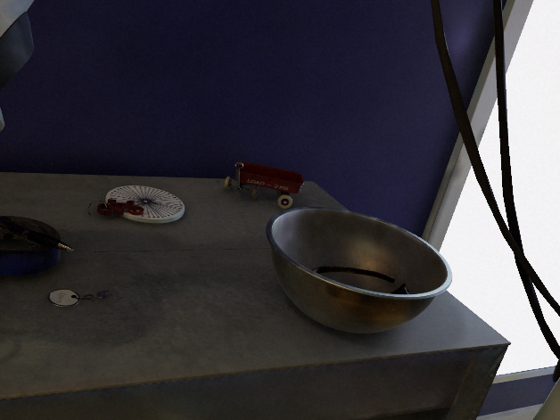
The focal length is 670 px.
The black sunglasses @ <388, 278> lies at roughly 0.76 metres from the camera.
Of the white round coaster @ <161, 201> and the white key tag @ <64, 295>, the one farther from the camera is the white round coaster.
Measured from the camera, the dark pen @ <29, 235> is 0.65 metres away.
